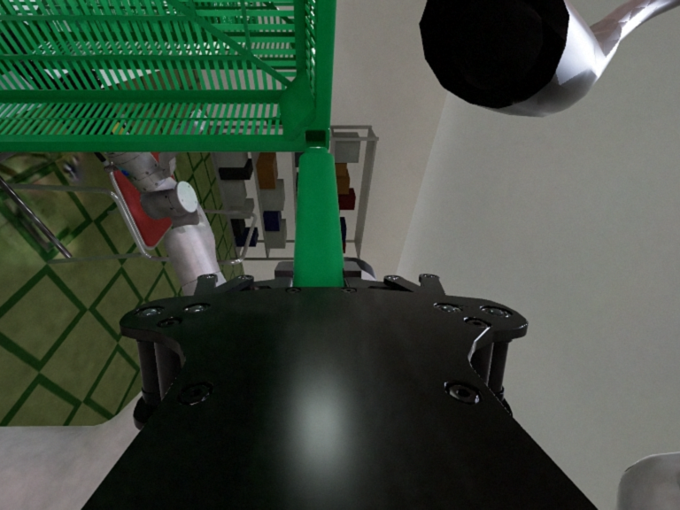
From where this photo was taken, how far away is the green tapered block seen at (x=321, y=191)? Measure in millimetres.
Somewhere near 147 millimeters.

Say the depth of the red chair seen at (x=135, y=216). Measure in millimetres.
It's about 968 millimeters away.

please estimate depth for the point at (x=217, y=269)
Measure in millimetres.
490 millimeters or so.

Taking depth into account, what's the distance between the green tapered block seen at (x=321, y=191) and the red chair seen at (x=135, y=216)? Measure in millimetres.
Best guess: 1151 millimeters.

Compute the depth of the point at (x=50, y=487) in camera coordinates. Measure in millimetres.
The depth is 122 millimeters.

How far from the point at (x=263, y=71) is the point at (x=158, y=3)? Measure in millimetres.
approx 77 millimeters

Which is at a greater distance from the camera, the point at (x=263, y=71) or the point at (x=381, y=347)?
The point at (x=263, y=71) is more distant.

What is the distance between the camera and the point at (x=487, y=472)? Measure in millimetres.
27 millimeters.

